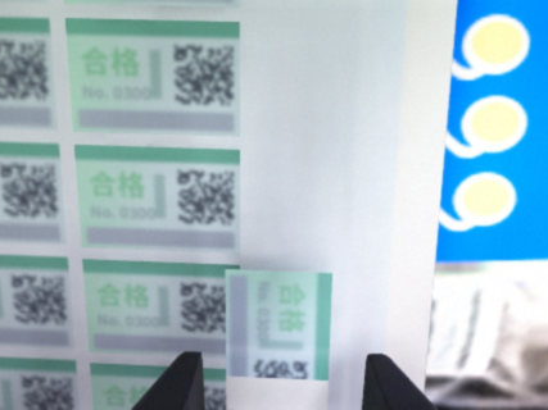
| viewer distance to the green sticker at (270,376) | 4.9 in |
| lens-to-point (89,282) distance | 4.9 in |
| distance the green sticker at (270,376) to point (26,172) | 2.0 in |
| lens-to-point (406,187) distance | 4.6 in |
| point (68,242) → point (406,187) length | 2.2 in |
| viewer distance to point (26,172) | 4.7 in |
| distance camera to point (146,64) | 4.4 in |
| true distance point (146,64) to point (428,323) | 2.4 in |
